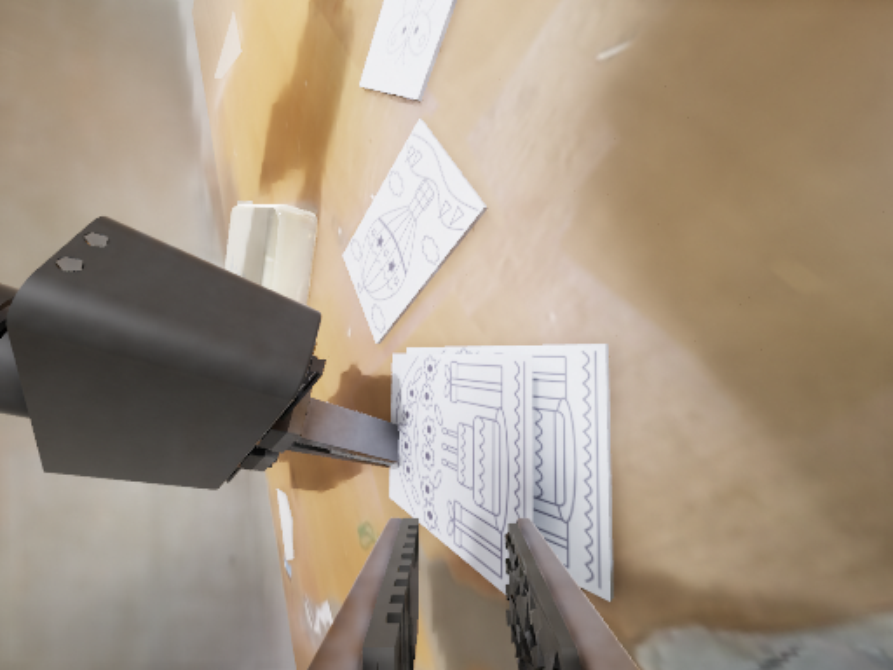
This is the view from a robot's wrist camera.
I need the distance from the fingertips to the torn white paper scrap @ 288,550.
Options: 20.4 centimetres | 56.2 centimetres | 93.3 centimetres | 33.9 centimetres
33.9 centimetres
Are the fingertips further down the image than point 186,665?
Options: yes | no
no
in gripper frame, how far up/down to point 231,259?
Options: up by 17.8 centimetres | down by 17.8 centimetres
up by 17.8 centimetres
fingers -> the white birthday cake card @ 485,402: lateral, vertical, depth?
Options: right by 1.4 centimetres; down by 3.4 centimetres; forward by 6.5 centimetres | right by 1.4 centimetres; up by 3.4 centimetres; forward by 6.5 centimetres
right by 1.4 centimetres; up by 3.4 centimetres; forward by 6.5 centimetres
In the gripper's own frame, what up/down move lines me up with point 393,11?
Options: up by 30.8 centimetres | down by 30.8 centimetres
up by 30.8 centimetres
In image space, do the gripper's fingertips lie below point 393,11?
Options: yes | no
yes
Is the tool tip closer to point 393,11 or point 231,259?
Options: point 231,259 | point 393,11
point 393,11
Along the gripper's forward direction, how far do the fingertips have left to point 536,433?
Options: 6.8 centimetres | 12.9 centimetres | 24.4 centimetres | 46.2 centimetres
6.8 centimetres
